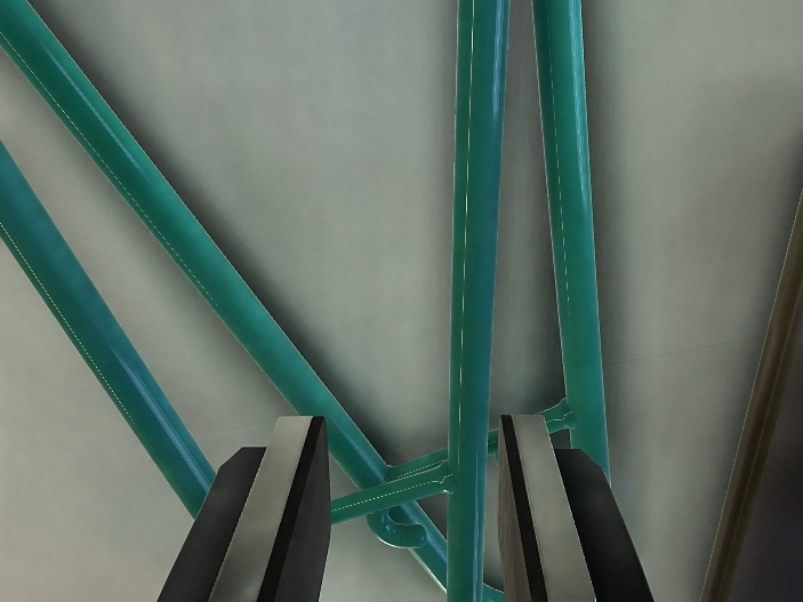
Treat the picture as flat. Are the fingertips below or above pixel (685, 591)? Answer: above
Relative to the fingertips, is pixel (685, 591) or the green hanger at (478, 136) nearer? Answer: green hanger at (478, 136)
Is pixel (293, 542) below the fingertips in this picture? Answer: yes
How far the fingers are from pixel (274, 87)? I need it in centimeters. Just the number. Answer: 8.0
